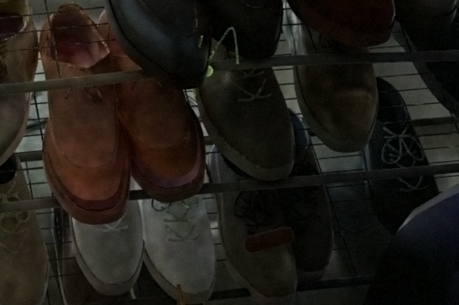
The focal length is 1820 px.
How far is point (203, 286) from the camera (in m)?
2.32
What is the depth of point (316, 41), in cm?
229.3
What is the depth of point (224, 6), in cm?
206.8
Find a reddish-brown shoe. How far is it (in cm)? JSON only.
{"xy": [89, 151], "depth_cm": 215.9}
